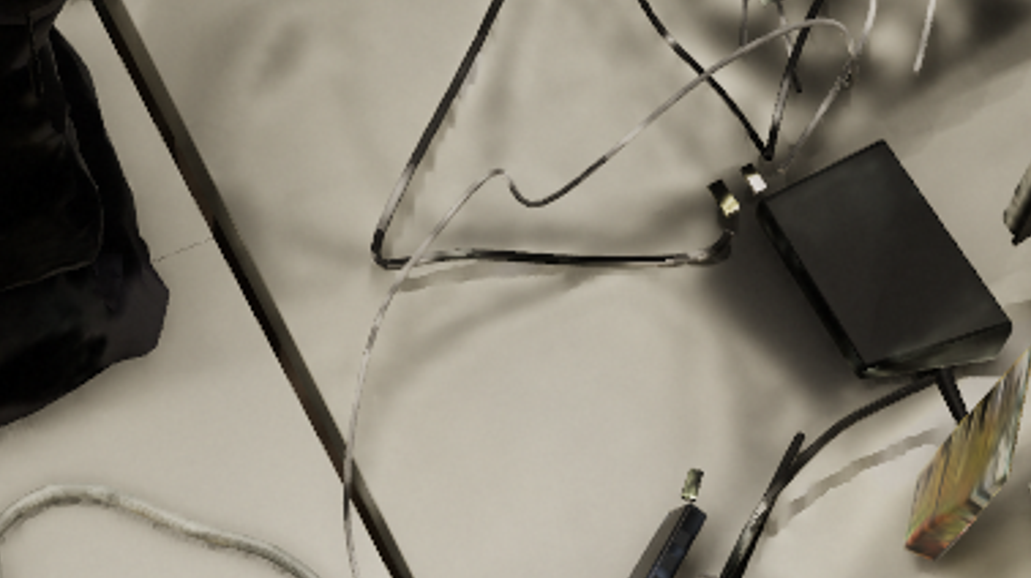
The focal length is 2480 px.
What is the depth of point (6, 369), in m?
1.298
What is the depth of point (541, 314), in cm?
138.1
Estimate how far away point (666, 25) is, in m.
1.449
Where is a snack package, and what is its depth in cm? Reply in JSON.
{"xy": [950, 475], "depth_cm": 129.6}
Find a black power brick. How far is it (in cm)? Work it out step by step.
Position in the image: (876, 293)
Endpoints: (818, 318), (949, 231)
Span in the image = √((949 − 818)² + (318 − 231)²) = 157 px
True span ≈ 8.6 cm
Depth = focal length × true span ÷ span in the image = 2480 × 8.6 ÷ 157 = 135.8 cm
